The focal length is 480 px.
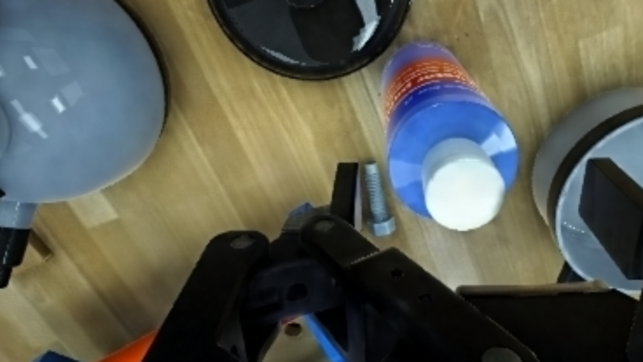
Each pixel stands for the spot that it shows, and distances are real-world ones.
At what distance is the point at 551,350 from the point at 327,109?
0.255 m

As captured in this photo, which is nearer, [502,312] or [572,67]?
[502,312]

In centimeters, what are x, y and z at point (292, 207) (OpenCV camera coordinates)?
(-1.8, 1.9, 35.3)

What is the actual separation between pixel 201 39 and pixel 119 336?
257mm

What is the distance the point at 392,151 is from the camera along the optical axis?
0.181 meters

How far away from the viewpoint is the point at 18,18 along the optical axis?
0.807 ft

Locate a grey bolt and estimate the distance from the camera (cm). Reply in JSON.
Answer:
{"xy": [378, 207], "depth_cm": 33.2}

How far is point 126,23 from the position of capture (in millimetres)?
283

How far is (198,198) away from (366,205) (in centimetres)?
11.9

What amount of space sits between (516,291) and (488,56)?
234 mm

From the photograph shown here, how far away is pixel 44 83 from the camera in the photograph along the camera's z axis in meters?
0.248

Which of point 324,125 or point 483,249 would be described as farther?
point 483,249

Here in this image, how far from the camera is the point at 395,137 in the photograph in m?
0.179

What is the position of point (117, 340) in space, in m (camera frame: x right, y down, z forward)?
(-0.162, 0.130, 0.422)

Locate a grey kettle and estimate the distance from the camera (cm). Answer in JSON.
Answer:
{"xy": [21, 133], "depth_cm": 25.2}

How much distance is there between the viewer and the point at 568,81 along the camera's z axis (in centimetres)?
29.3

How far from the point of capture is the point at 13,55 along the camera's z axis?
24.3 cm

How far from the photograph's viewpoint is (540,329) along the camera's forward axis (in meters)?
0.083

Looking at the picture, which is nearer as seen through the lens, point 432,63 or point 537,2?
point 432,63

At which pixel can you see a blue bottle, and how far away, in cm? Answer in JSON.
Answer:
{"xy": [420, 69], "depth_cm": 22.5}
